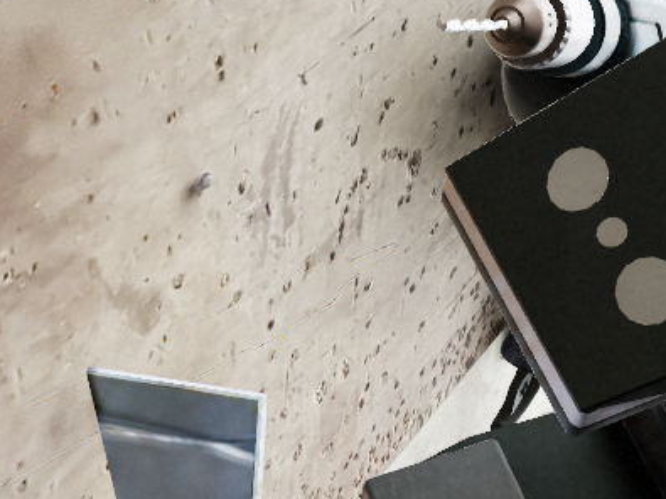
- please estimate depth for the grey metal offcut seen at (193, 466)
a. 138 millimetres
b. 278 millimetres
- a. 138 millimetres
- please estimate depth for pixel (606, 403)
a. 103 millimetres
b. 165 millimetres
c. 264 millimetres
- a. 103 millimetres
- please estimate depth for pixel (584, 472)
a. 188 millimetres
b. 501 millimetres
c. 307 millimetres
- a. 188 millimetres
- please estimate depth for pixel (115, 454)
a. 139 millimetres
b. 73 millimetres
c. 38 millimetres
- a. 139 millimetres
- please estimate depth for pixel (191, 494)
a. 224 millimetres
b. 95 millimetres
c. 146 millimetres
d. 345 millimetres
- c. 146 millimetres
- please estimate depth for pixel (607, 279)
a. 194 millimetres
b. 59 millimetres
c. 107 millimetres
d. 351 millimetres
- c. 107 millimetres
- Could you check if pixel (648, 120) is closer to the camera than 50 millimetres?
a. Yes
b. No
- b. No
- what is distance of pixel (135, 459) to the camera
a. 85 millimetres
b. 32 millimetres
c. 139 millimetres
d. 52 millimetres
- c. 139 millimetres
